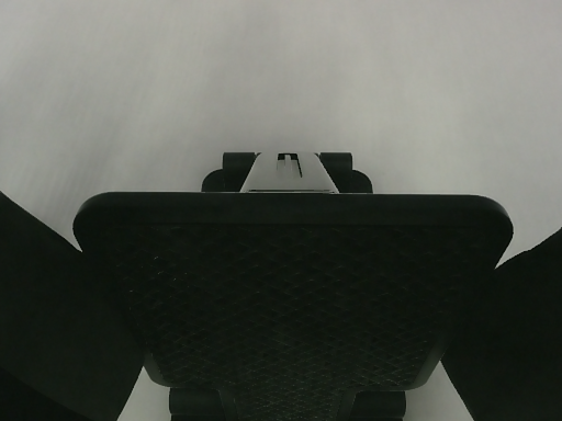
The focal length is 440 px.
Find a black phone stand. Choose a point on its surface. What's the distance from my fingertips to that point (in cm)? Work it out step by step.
Where the fingertips would meet: at (288, 294), depth ≈ 10.2 cm
Black phone stand: at (225, 274), depth ≈ 7.6 cm
Forward = object depth - fingertip depth = 7.6 - 10.2 = -2.6 cm
Right of the fingertips ≈ -1.1 cm
Down from the fingertips ≈ -0.8 cm
Total distance = sqrt(forward^2 + right^2 + down^2) = sqrt((-2.6)^2 + (-1.1)^2 + (-0.8)^2) = 2.9 cm
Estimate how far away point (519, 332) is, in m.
0.07
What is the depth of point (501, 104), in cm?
23.4
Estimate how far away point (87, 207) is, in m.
0.07
